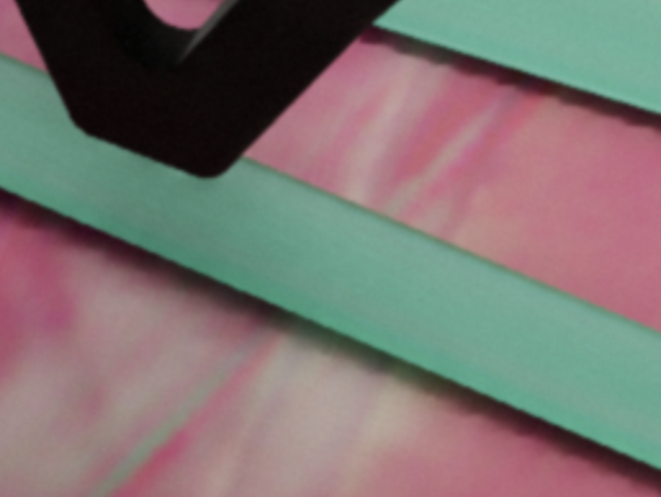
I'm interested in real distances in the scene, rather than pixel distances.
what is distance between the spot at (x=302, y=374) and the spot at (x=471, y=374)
Approx. 1.6 cm
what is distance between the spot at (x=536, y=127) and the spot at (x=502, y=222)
Approx. 1.3 cm
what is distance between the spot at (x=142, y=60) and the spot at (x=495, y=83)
Approx. 6.4 cm
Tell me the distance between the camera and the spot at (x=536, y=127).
Approx. 56.8 cm
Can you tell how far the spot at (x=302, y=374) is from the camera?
Approx. 54.4 cm
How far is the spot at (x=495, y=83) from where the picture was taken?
Approx. 57.1 cm
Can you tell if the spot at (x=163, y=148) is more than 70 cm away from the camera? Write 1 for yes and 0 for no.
0
